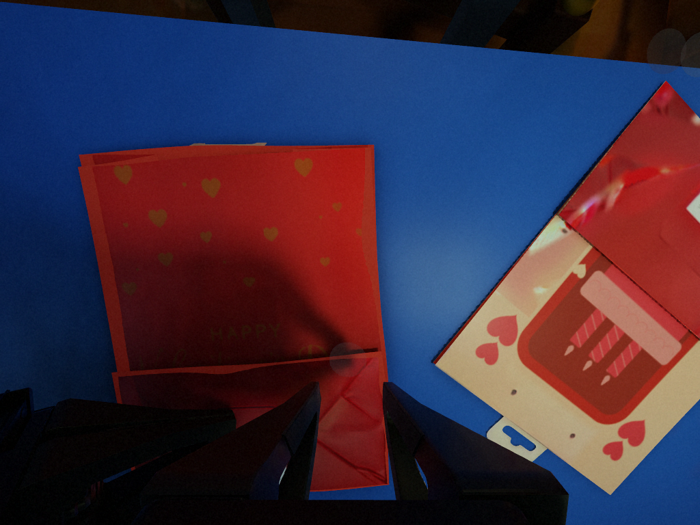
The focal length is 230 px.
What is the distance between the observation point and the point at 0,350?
0.506ft

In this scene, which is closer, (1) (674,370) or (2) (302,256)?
(2) (302,256)

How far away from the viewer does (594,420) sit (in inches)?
6.88

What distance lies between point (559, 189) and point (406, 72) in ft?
0.419

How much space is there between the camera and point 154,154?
5.39 inches

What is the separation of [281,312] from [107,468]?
94 millimetres

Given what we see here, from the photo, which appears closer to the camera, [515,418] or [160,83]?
[160,83]

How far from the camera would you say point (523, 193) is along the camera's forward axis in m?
0.152

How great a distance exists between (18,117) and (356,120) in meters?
0.203

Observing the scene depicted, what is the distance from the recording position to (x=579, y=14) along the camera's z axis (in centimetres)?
29.9

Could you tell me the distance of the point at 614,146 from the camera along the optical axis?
0.148 m

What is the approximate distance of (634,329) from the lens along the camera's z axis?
16.7 cm

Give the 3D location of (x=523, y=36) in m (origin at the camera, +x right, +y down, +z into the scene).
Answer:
(0.272, -0.353, 0.353)

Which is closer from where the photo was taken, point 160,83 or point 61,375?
point 160,83

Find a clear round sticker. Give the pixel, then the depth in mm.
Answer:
(357, 351), 143 mm

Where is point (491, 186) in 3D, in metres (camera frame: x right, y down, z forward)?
(0.094, -0.051, 0.151)

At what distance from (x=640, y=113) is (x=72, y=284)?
388mm

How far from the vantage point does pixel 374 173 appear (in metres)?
0.147
